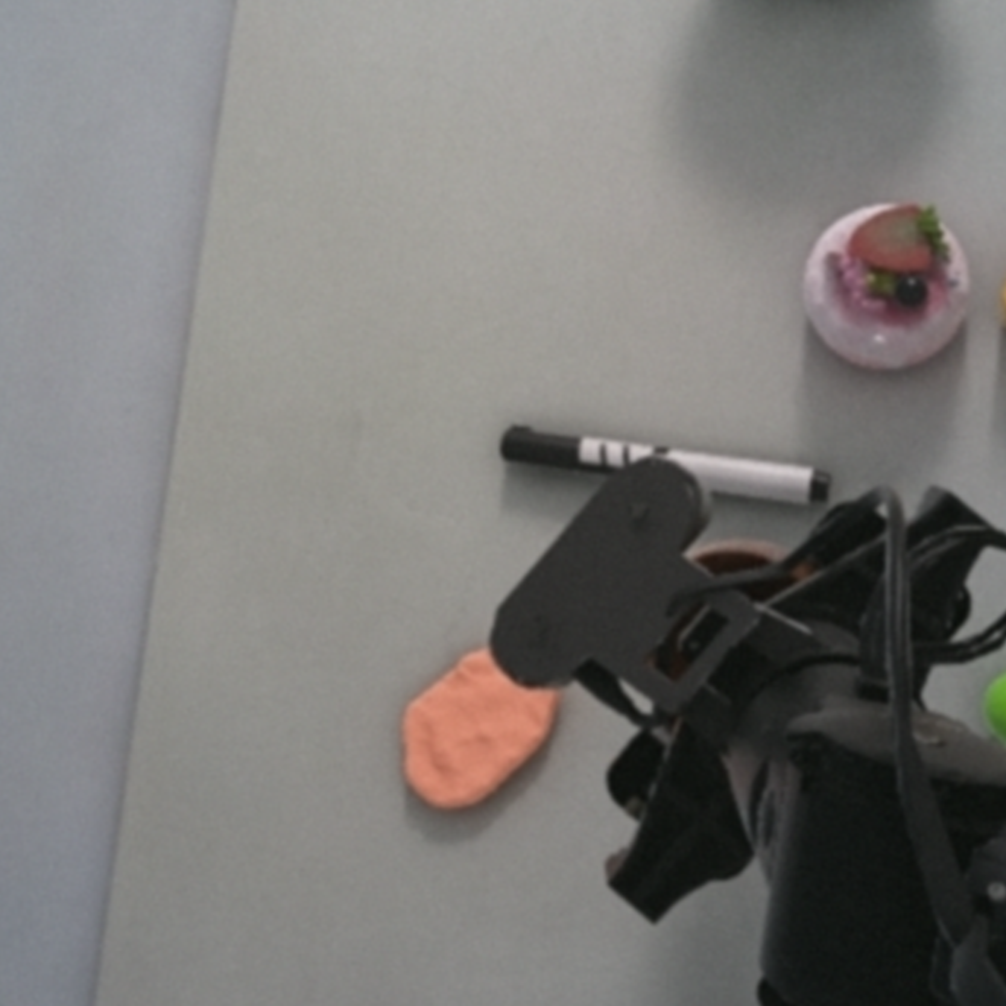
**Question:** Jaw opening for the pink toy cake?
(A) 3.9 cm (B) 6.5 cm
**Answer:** (B) 6.5 cm

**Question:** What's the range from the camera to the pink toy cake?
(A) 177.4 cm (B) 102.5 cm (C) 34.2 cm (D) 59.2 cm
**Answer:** (D) 59.2 cm

